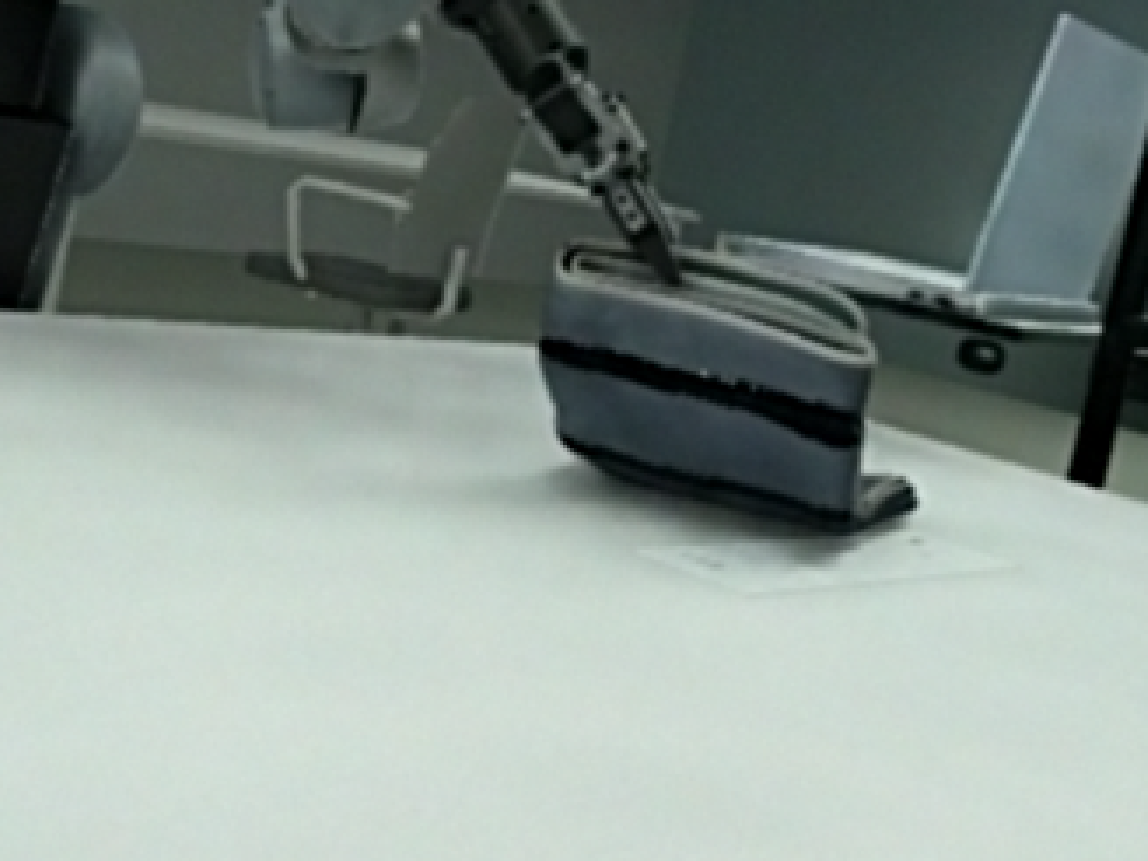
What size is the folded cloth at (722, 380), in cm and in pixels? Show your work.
Real size ≈ 17.7 cm
Edge pixels: (543, 336), (863, 416)
Size in the image = √((863 - 543)² + (416 - 336)²) = 330 px
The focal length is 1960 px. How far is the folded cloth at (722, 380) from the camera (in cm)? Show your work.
Distance = focal length · real size / size in the image = 1960 · 17.7 / 330 = 105.1 cm
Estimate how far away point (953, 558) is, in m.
1.134
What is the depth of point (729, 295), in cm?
103.9
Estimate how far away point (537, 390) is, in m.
1.490
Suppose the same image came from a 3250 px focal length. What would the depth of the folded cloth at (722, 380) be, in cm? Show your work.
Distance = focal length · real size / size in the image = 3250 · 17.7 / 330 = 174.3 cm
